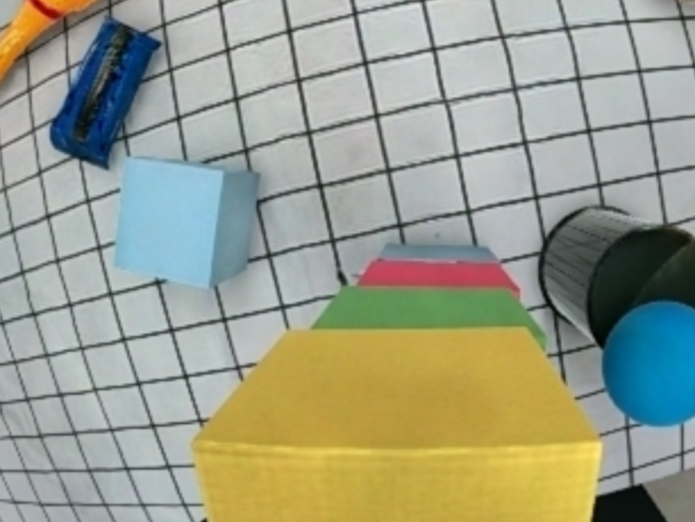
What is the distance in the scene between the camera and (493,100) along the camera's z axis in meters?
0.328

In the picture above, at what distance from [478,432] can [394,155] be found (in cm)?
28.1

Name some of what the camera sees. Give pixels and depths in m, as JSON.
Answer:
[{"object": "light blue cube", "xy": [207, 200], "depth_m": 0.295}, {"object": "pink cube", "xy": [491, 278], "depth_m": 0.233}, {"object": "blue ball", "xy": [664, 361], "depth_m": 0.187}]

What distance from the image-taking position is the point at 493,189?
337 millimetres

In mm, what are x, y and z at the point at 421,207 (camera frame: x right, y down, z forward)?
(50, -36, 347)

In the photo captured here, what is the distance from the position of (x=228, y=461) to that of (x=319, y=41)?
0.318 meters

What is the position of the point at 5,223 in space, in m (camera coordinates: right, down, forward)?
(-0.313, -0.034, 0.402)

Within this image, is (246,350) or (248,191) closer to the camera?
(248,191)

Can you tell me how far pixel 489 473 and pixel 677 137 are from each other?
13.36 inches

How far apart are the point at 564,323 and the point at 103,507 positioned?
1.489 ft

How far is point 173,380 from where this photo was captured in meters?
0.396

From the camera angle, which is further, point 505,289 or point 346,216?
point 346,216

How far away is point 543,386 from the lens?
0.098 meters

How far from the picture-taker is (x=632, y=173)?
320 mm

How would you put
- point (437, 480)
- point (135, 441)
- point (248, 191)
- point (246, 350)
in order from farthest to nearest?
point (135, 441), point (246, 350), point (248, 191), point (437, 480)

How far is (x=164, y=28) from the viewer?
0.354 m

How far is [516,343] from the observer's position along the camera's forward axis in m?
0.126

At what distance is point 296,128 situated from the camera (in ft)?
1.148
